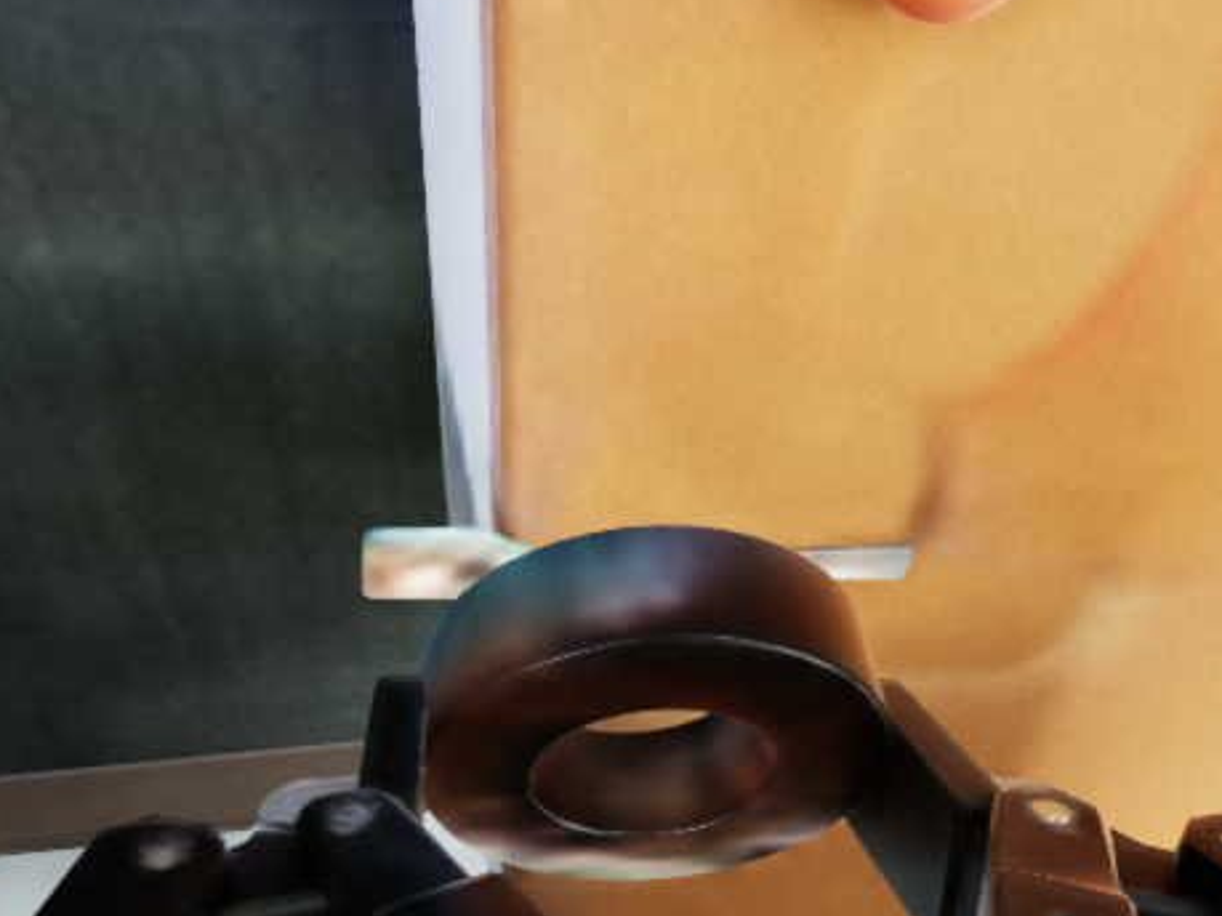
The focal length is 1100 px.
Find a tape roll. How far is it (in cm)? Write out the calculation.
Pixel: (720, 656)
Opposite edges: (426, 707), (883, 697)
Apparent size = sqrt((883 - 426)**2 + (707 - 697)**2) = 457 px
Real size ~ 5.9 cm
Distance from the camera = focal length * real size / apparent size = 1100 * 5.9 / 457 = 14.2 cm
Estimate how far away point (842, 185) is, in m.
0.226
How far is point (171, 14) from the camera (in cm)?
70.1
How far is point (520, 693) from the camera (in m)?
0.137
